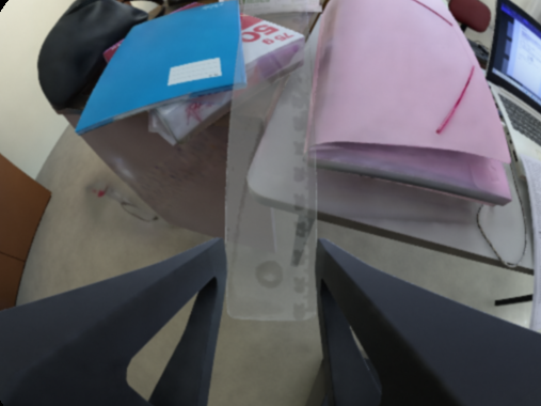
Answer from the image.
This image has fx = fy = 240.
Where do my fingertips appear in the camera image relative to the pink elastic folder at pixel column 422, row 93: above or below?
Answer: below
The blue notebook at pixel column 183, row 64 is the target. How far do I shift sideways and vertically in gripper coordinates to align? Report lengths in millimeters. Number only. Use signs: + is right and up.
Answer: -109, 102
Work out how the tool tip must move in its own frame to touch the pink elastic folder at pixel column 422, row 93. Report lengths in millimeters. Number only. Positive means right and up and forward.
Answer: 135, 70, 143
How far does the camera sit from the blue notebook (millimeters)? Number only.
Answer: 216
